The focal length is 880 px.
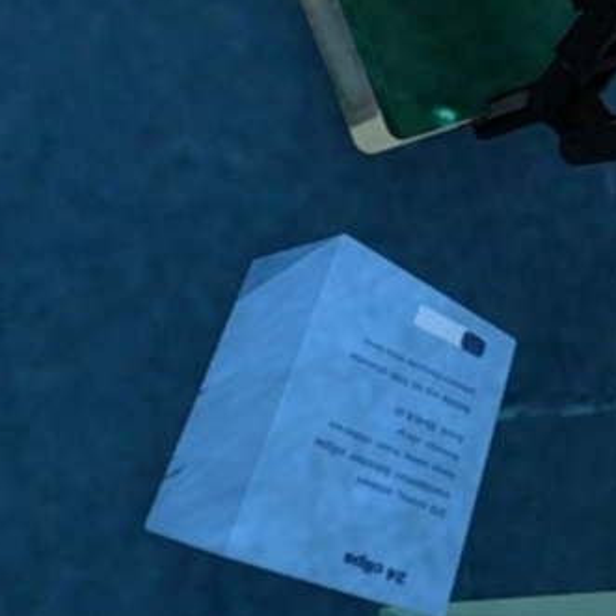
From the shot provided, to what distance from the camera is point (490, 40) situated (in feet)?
1.04

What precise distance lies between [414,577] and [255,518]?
2.10 inches

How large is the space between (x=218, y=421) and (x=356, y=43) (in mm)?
135

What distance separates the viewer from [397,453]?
0.819 ft

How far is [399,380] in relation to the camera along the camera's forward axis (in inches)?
9.94

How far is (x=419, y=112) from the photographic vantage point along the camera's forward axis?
0.977ft

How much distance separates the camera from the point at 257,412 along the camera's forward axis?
0.785ft

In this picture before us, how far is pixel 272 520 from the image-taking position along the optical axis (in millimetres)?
227

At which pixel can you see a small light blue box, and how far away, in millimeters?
(326, 443), 238 millimeters

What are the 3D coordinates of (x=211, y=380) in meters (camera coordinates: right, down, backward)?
(-0.030, 0.022, -0.274)

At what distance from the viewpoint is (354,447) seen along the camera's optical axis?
24.2cm

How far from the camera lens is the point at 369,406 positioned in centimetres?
24.6

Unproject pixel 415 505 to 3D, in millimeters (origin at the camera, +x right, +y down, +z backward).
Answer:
(30, 55, -251)

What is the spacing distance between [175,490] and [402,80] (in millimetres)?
153
